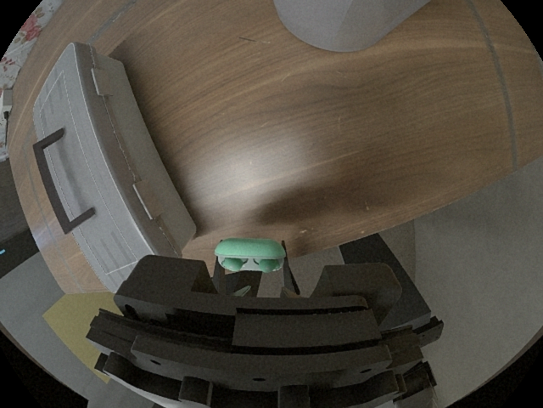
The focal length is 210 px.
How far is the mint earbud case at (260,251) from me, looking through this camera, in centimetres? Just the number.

16.1

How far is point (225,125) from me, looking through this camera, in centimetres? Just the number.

22.8

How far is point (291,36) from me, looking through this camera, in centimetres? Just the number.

18.6

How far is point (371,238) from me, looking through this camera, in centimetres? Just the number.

62.1

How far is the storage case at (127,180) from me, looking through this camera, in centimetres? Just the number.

17.1

